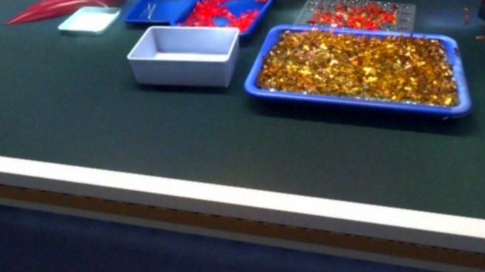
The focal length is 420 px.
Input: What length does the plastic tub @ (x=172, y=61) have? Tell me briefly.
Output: About 20.3cm.
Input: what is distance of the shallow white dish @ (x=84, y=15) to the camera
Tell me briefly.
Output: Its depth is about 105.4cm.
